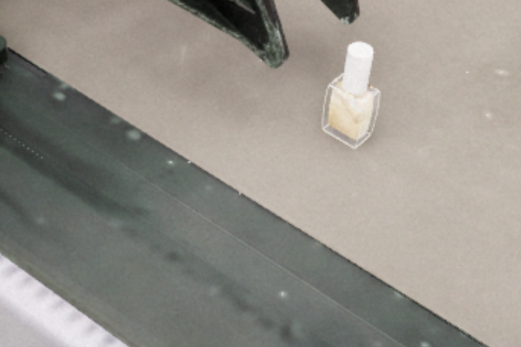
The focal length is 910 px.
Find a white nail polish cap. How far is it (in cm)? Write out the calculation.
Location: (357, 58)
Edge pixels: (353, 94), (361, 42)
Size in the image = sqrt((361 - 353)**2 + (94 - 42)**2) = 53 px
Real size ~ 3.1 cm
Distance from the camera = focal length * real size / size in the image = 910 * 3.1 / 53 = 53.2 cm
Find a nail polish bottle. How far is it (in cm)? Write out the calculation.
Location: (358, 113)
Edge pixels: (324, 100), (374, 122)
Size in the image = sqrt((374 - 324)**2 + (122 - 100)**2) = 55 px
Real size ~ 3.4 cm
Distance from the camera = focal length * real size / size in the image = 910 * 3.4 / 55 = 56.3 cm
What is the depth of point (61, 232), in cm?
47.9
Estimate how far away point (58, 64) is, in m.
0.58
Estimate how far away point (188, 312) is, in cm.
45.4
